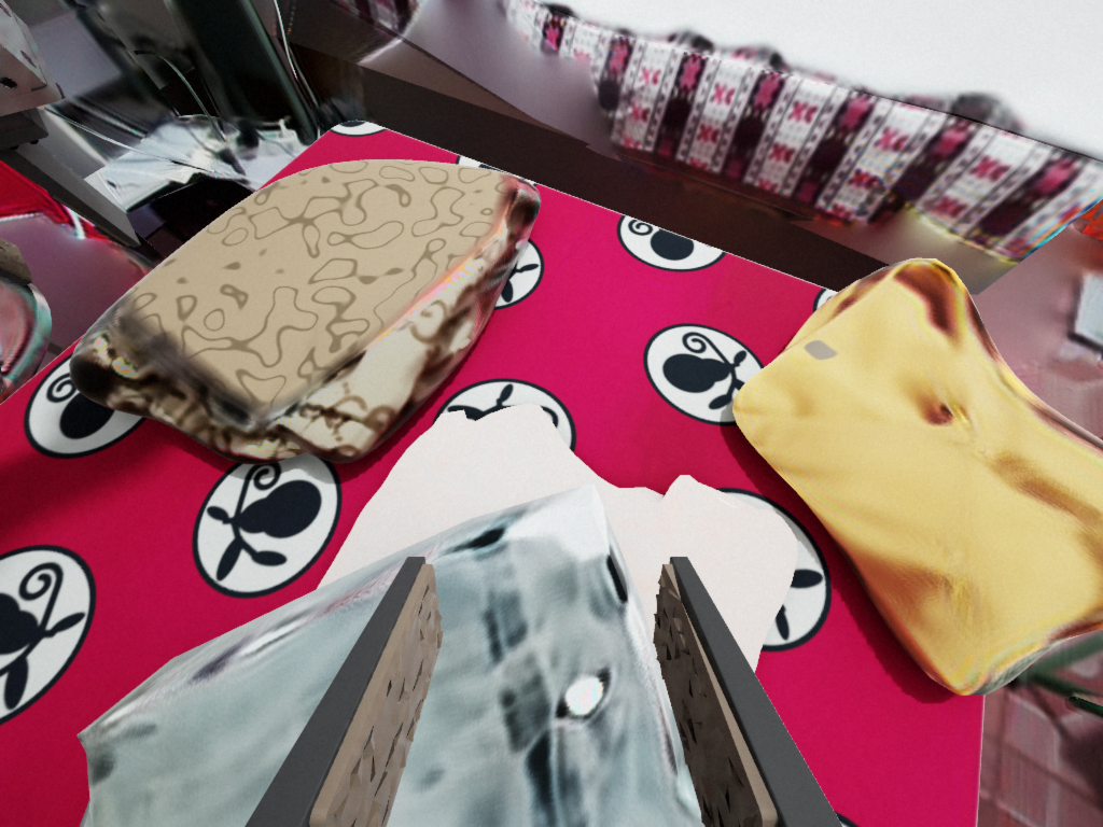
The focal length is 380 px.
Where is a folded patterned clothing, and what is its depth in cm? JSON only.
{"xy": [304, 260], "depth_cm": 36.2}
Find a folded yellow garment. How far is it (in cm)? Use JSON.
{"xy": [930, 545], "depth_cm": 24.9}
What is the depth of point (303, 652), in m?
0.182
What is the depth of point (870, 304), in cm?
32.9
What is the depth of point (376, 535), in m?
0.286
